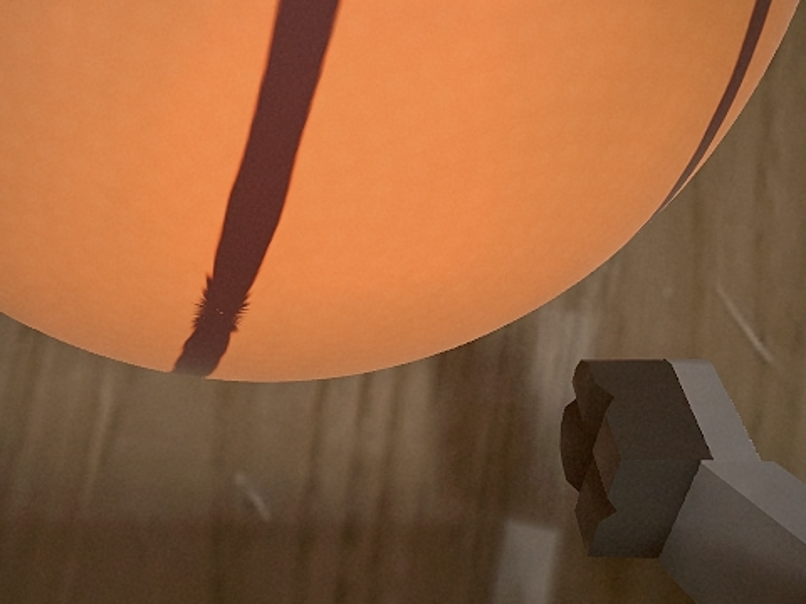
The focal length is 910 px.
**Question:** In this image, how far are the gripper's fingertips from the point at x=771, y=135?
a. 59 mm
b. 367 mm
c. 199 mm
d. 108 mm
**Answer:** d. 108 mm

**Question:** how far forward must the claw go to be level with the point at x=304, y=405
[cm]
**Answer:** 2.5 cm

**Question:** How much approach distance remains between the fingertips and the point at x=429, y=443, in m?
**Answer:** 0.020 m

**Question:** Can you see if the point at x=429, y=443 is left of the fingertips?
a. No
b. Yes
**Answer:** a. No

